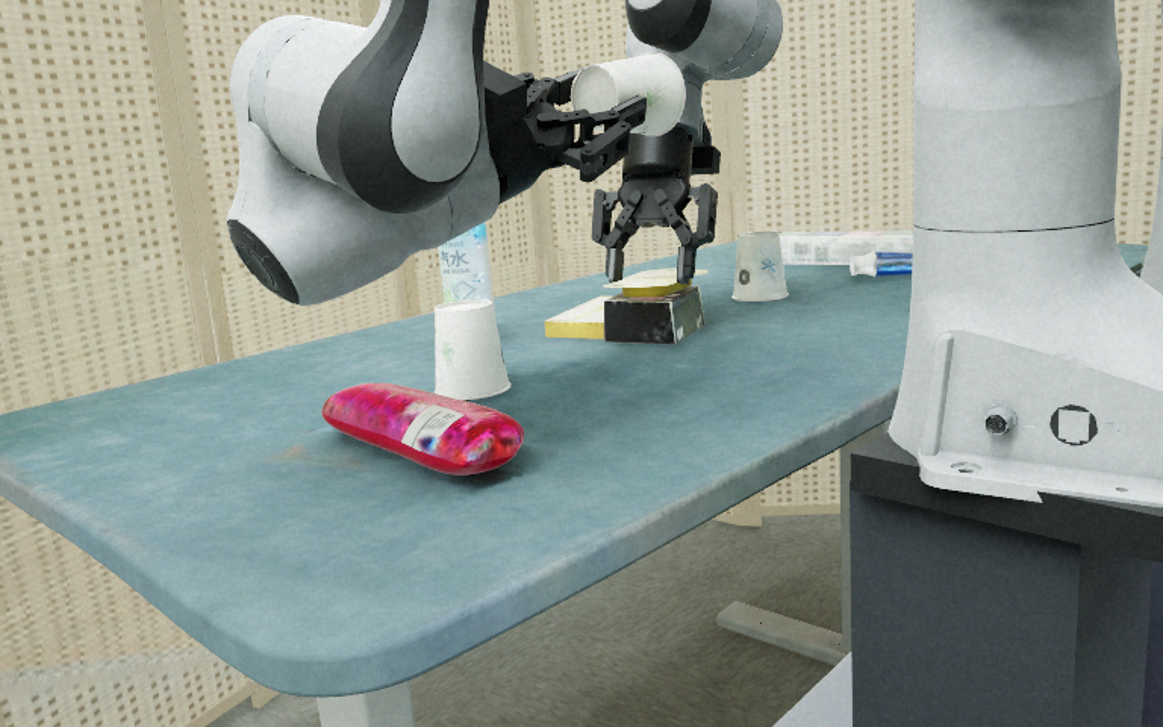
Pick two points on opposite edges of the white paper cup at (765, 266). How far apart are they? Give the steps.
Physical size ≈ 6.0 cm
Endpoints: (735, 266), (784, 266)
Size in the image = 784 − 735 = 49 px
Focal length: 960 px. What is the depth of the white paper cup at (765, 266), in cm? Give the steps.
Depth = focal length × physical size / size in the image = 960 × 6.0 / 49 = 117.6 cm
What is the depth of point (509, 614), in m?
0.511
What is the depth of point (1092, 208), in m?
0.524
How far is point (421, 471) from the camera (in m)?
0.690
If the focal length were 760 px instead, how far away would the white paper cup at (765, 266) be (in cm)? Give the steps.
Depth = focal length × physical size / size in the image = 760 × 6.0 / 49 = 93.1 cm
